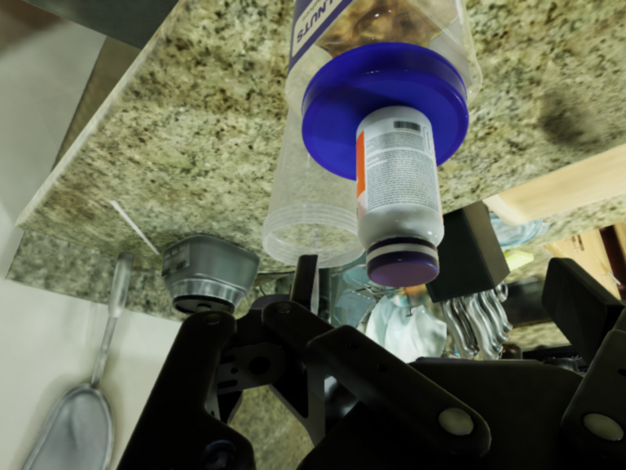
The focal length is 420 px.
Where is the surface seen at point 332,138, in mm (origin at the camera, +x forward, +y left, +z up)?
(291, -14, 67)

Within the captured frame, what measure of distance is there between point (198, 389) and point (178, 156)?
55.3cm

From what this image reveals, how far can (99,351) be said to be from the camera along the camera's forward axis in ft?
2.700

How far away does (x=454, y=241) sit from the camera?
745 millimetres

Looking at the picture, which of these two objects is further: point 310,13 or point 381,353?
point 310,13

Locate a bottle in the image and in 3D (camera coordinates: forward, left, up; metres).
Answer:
(388,168), at (0.237, -0.043, 0.038)

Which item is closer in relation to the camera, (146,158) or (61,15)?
(146,158)

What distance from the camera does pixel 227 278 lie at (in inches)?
31.65

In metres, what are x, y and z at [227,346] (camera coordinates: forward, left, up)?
(0.108, 0.022, -0.029)

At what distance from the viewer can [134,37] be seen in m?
0.823

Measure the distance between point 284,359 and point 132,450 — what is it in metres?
0.048

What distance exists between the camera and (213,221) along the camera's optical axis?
761mm

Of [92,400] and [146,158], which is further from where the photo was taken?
[92,400]

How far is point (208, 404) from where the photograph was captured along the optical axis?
9.0cm

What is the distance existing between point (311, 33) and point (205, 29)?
0.170 m

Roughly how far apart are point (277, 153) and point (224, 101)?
0.109 metres

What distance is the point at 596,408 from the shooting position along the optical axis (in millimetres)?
74

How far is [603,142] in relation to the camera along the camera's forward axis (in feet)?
1.741
